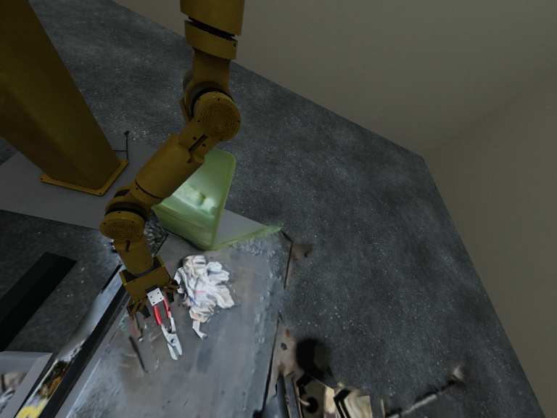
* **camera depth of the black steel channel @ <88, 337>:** 47.1 centimeters.
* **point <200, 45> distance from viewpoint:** 24.0 centimeters.
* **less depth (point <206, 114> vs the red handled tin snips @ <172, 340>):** Point <206, 114>.
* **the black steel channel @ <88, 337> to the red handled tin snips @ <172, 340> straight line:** 21.7 centimeters.
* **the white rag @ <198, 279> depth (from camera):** 65.1 centimeters.
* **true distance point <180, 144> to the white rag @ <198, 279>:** 53.7 centimeters.
